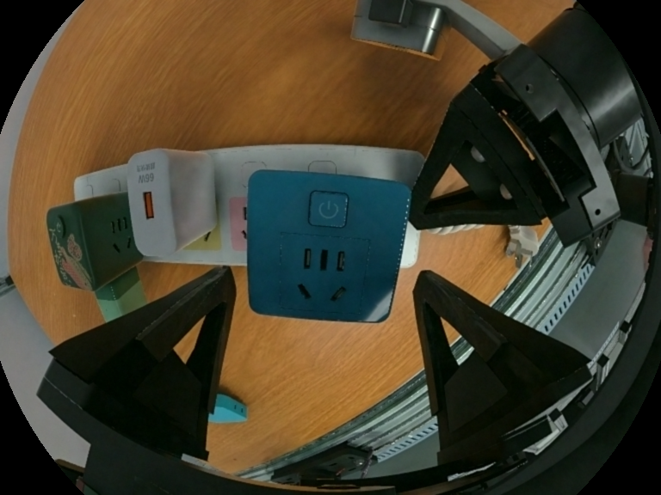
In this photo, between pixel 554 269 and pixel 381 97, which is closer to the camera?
pixel 381 97

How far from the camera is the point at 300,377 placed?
219 millimetres

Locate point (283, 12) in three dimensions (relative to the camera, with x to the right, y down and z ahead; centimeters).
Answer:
(-3.8, -18.9, 12.5)

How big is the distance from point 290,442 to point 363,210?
346 millimetres

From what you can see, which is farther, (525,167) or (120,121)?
(120,121)

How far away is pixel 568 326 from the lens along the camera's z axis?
23.4 cm

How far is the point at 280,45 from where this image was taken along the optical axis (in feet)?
0.44

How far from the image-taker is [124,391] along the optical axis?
3.2cm

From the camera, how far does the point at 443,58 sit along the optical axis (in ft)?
0.46

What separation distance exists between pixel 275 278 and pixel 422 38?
117mm

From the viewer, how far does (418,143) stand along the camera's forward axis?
0.526ft

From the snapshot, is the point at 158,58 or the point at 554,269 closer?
the point at 158,58

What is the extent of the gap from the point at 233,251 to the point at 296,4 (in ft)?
0.67

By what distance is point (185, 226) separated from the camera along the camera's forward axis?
10.3 centimetres

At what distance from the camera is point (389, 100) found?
151mm

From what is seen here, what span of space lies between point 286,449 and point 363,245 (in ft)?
1.20

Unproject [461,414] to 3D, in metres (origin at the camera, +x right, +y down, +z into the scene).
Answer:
(0.043, 0.055, 0.058)
